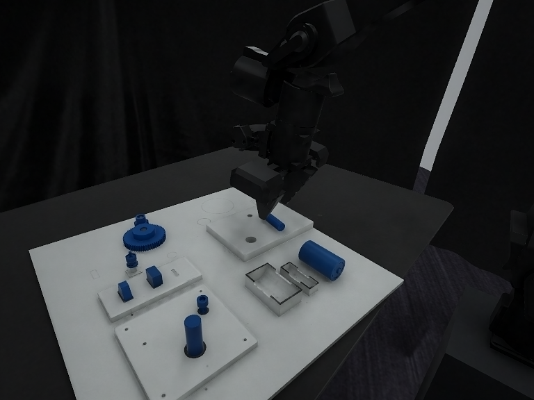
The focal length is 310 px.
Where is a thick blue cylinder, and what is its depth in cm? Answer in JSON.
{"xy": [332, 265], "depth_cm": 41.1}
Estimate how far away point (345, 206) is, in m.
0.63
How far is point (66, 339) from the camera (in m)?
0.33
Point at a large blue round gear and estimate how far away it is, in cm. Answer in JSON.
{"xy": [156, 235], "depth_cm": 48.6}
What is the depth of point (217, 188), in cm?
68.0
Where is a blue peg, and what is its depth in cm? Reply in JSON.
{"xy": [195, 331], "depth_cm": 29.4}
